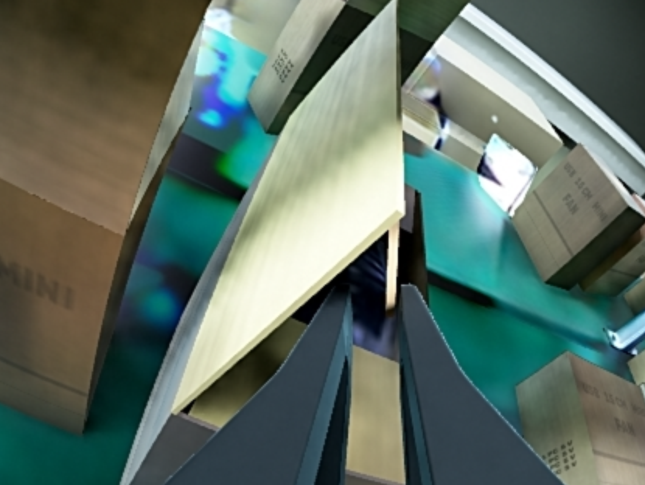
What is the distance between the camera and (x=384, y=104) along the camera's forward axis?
0.357ft

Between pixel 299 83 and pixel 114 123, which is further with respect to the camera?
pixel 299 83

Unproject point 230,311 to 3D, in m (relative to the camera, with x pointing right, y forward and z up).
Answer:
(-0.025, 0.124, -0.019)

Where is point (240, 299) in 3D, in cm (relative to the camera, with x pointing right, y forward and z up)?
(-2.2, 12.2, -1.5)

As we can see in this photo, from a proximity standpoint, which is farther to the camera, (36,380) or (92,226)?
(36,380)

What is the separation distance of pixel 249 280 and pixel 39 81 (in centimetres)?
8.2

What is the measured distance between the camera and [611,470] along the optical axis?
0.403 meters

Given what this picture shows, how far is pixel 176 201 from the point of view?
0.502 meters

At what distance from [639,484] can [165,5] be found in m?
0.615

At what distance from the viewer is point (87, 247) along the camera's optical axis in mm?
160

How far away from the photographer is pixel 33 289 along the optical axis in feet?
0.589

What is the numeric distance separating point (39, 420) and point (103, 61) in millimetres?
295

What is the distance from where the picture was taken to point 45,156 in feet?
0.426

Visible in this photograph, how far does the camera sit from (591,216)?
0.771 m

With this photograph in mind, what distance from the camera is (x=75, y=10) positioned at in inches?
3.67

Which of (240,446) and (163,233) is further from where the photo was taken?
(163,233)

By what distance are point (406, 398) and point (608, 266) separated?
3.237ft
